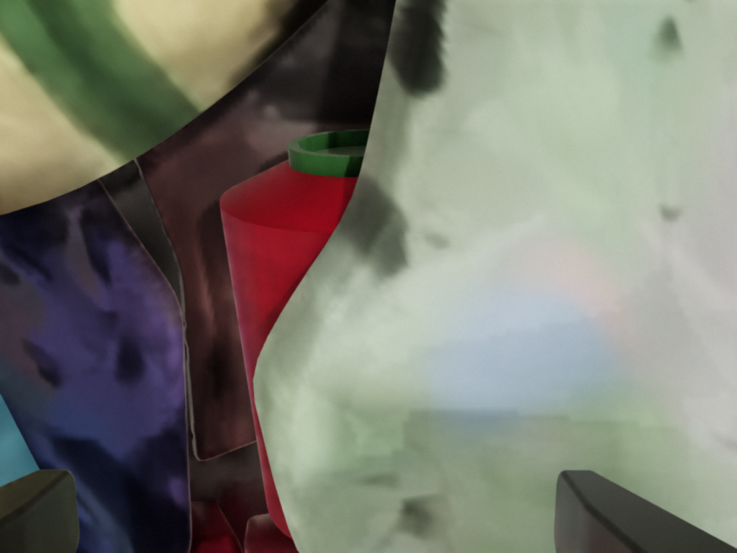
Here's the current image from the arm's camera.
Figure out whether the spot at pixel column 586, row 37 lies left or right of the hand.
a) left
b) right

b

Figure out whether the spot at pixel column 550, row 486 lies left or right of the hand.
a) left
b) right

b

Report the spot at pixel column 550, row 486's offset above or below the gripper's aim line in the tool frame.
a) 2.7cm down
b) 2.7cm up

a

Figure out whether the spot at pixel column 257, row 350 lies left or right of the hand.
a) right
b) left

b

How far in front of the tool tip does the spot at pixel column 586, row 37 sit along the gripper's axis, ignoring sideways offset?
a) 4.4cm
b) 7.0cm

b

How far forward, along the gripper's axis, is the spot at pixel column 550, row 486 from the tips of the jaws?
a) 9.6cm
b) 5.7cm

b

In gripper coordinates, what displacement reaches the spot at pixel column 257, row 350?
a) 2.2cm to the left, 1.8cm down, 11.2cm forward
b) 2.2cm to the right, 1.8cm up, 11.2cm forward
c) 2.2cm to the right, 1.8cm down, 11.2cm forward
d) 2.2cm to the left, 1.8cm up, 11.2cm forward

a

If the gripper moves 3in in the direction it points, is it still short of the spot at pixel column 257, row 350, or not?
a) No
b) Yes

b

